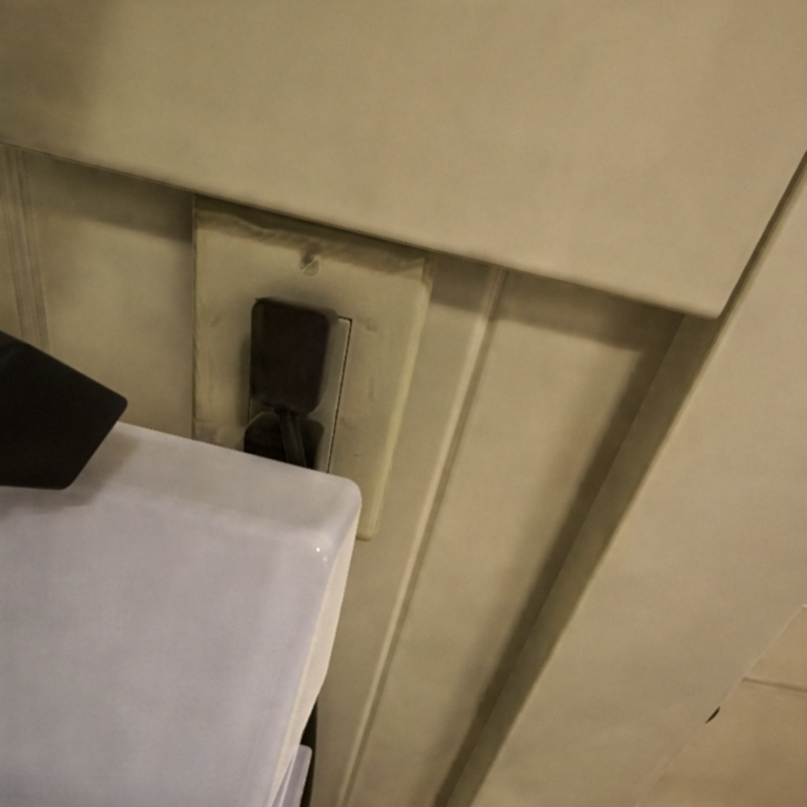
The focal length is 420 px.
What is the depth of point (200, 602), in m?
0.114
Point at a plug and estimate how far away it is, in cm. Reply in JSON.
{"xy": [303, 335], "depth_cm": 12.5}
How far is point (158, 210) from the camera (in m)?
0.143
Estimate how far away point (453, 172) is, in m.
0.117
